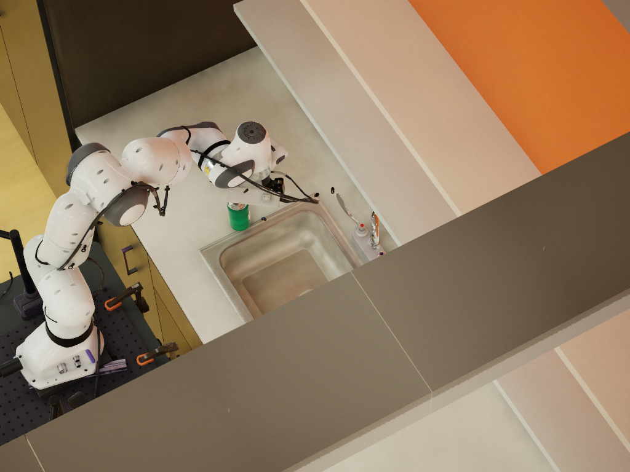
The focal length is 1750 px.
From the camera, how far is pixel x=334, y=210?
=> About 4.73 meters.
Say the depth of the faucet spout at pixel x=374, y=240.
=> About 4.43 meters from the camera.
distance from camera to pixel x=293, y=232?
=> It's roughly 4.78 meters from the lens.
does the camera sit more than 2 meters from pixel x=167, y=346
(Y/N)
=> Y
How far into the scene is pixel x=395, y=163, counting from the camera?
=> Roughly 4.20 meters.
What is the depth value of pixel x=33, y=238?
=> Close to 4.20 meters.
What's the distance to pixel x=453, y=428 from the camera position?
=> Its depth is about 4.38 meters.
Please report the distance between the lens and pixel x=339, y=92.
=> 4.31 meters.
